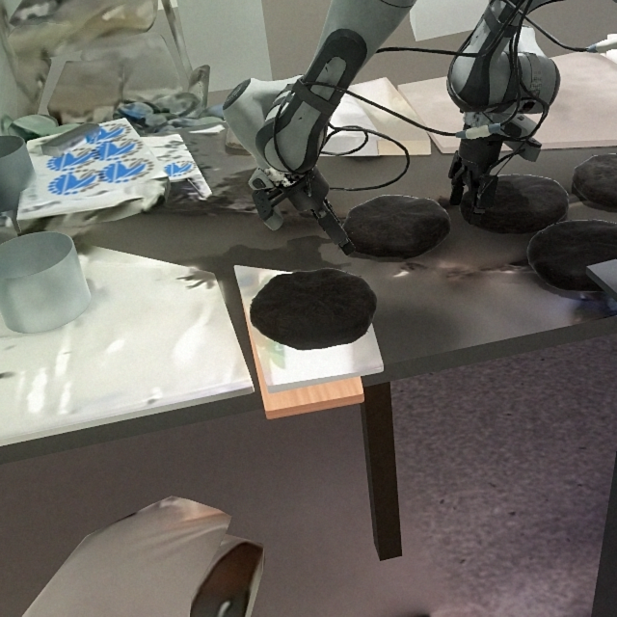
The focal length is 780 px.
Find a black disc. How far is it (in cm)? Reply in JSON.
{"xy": [415, 219], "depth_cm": 146.7}
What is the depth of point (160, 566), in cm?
109.5
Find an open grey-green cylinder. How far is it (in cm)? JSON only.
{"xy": [62, 292], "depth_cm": 133.3}
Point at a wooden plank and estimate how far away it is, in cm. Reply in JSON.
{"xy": [320, 399], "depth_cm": 111.3}
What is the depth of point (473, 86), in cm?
121.6
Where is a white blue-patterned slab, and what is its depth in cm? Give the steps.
Pixel: (104, 182)
Opposite edges: (20, 192), (157, 160)
Size in pixels = sqrt((157 - 20)**2 + (192 - 160)**2) = 141 px
True size ~ 32.4 cm
Distance = focal length * true size / size in pixels = 780 * 32.4 / 141 = 179.2 cm
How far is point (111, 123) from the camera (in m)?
2.10
